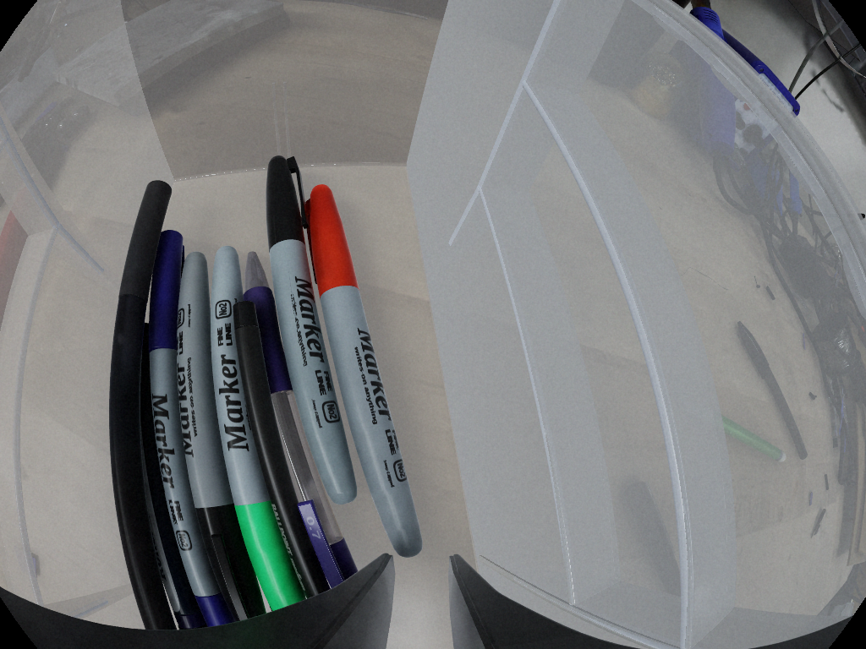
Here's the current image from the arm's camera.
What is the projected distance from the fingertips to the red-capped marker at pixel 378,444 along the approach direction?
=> 2 cm
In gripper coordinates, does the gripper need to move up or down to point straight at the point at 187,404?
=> Up
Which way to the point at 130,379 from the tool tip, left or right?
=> Left
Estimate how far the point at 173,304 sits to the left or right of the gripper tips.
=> 8 cm to the left
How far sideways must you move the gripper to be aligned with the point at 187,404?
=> 7 cm to the left
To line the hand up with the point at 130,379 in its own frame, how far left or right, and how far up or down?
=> 9 cm to the left; 5 cm up
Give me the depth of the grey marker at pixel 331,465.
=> 9 cm
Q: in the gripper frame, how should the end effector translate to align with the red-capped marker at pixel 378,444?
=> 1 cm to the left; 3 cm up
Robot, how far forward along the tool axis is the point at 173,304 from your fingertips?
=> 3 cm
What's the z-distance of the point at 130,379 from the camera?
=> 8 cm
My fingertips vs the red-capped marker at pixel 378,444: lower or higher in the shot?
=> Lower
